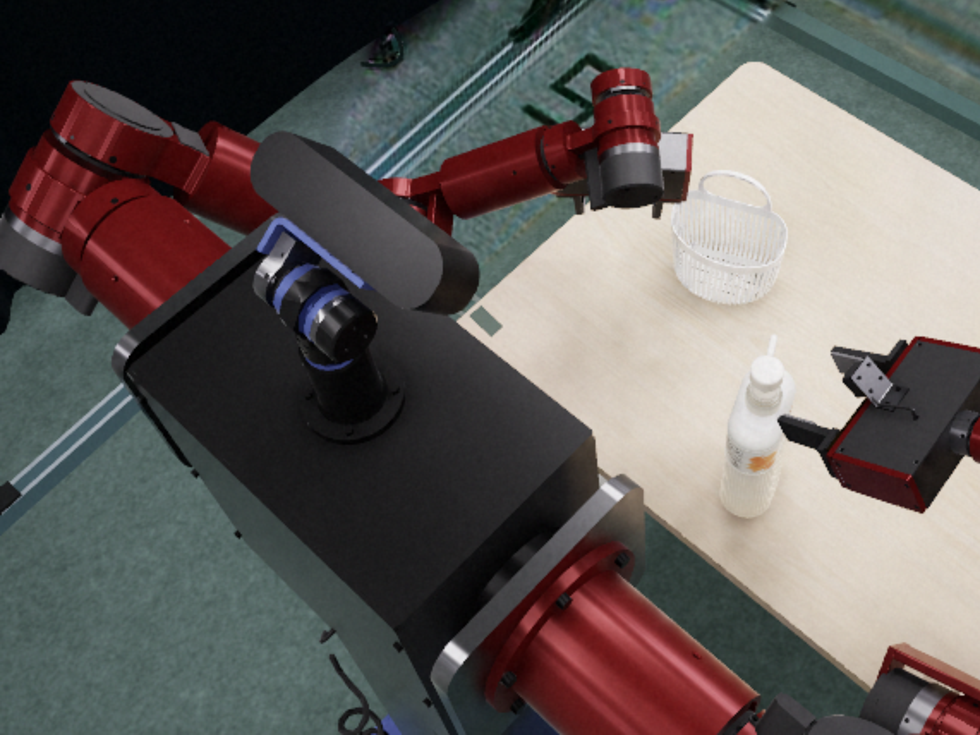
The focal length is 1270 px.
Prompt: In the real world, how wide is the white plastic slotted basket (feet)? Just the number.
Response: 0.4

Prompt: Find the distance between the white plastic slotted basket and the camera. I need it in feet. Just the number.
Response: 4.8

